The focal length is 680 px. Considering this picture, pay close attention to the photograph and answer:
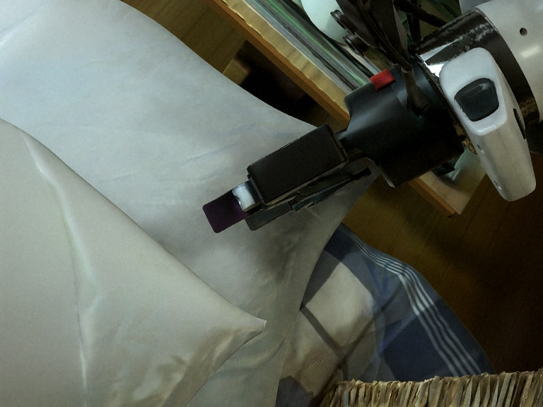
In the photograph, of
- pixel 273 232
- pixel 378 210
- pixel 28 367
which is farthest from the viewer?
pixel 378 210

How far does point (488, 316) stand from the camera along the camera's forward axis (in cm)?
181.8

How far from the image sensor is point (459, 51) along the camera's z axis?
0.43 meters

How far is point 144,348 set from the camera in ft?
1.67

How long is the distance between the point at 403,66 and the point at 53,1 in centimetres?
50.5

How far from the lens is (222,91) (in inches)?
30.60

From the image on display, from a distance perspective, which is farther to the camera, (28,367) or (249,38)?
(249,38)

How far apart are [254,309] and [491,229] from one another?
1.35 metres

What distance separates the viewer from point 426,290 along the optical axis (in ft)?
2.90

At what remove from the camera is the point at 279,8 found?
0.87 metres

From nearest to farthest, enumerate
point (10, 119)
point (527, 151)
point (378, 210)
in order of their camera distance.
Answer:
point (527, 151) < point (10, 119) < point (378, 210)

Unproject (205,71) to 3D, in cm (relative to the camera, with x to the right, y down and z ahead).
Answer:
(-7.6, -15.2, 79.0)

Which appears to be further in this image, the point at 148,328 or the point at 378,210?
the point at 378,210

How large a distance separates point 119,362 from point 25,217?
129mm

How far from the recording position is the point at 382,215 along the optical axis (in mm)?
1778

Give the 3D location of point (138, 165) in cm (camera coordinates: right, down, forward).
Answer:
(-13.2, -3.8, 68.1)

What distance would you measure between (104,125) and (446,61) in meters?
0.38

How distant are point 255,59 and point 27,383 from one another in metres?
0.60

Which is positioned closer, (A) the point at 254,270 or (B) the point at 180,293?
(B) the point at 180,293

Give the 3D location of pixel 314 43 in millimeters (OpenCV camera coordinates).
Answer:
(55, -207, 883)

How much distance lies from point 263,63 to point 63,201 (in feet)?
1.65

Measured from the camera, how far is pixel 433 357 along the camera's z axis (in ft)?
2.73

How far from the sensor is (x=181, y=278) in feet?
1.72
